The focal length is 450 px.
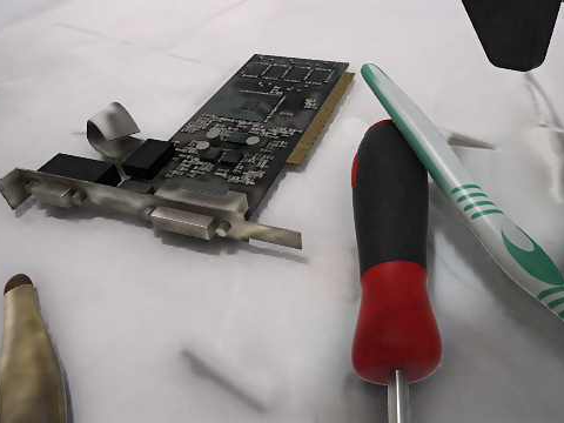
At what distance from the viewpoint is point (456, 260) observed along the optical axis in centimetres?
16.1

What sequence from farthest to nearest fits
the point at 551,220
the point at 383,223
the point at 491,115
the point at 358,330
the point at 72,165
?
the point at 491,115, the point at 72,165, the point at 551,220, the point at 383,223, the point at 358,330

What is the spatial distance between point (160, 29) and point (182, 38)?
28 mm

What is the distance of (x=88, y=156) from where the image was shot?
0.756 feet

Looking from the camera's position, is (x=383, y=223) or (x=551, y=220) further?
(x=551, y=220)

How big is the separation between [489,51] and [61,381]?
0.14 meters

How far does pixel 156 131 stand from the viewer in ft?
0.80

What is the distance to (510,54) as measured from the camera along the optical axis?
0.09m

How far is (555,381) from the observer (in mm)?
125

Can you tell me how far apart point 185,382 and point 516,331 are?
0.342 ft

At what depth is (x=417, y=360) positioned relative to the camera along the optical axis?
11.5 cm

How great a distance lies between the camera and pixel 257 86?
26.0 cm

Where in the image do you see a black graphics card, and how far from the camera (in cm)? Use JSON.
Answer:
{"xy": [192, 166], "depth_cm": 20.9}

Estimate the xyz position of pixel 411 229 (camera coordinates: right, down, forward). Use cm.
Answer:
(4.2, 0.6, 14.4)

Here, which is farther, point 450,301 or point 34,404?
point 450,301

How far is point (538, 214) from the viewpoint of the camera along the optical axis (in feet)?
0.57

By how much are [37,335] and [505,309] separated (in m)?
0.15

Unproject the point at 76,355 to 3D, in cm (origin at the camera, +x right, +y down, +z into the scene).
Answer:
(-6.6, 4.6, 14.8)

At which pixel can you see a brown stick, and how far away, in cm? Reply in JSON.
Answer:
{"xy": [32, 351], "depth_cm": 14.1}
